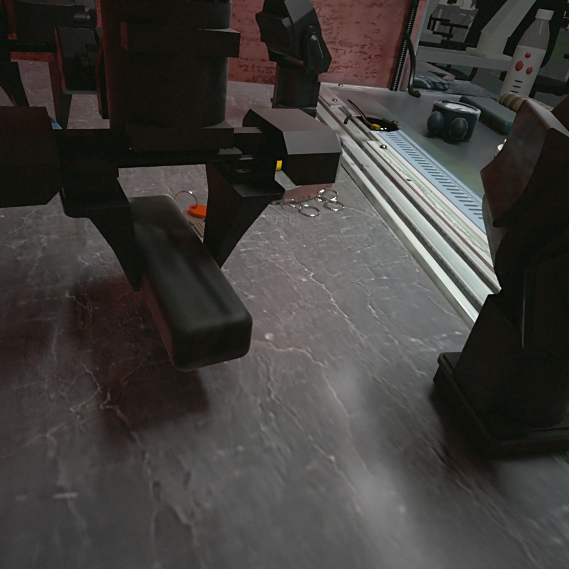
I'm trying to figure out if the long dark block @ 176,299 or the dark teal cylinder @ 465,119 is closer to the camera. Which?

The long dark block

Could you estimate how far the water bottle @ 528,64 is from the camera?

100.1 centimetres

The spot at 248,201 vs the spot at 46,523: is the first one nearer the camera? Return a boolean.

False

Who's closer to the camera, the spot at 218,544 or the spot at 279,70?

The spot at 218,544

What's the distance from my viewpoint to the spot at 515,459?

25.4 centimetres

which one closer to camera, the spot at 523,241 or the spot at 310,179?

The spot at 523,241

